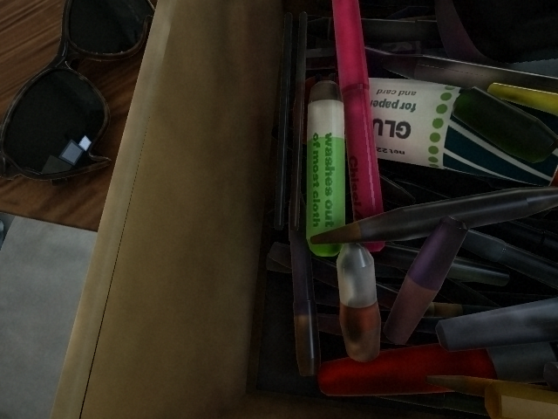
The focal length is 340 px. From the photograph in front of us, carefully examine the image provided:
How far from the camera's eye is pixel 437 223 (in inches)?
3.44

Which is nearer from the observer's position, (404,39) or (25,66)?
(404,39)

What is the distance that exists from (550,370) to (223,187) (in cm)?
9.1

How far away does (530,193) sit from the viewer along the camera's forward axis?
0.086 metres

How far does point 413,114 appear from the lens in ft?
0.335

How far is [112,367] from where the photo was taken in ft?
0.154

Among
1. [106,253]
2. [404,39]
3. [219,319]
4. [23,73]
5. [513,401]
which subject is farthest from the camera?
[23,73]

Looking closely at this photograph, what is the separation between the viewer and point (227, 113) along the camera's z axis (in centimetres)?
9.7

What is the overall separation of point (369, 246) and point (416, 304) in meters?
0.021

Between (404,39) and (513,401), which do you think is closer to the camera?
(513,401)

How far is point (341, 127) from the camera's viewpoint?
10.3 cm

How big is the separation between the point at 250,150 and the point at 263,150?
0.026 metres

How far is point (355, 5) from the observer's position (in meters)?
0.108

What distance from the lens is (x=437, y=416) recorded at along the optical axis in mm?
124

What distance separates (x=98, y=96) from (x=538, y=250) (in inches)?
8.16

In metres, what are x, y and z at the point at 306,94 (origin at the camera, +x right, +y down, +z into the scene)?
(0.010, -0.041, 0.123)

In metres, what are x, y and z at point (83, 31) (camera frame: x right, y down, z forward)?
(-0.104, -0.094, 0.182)
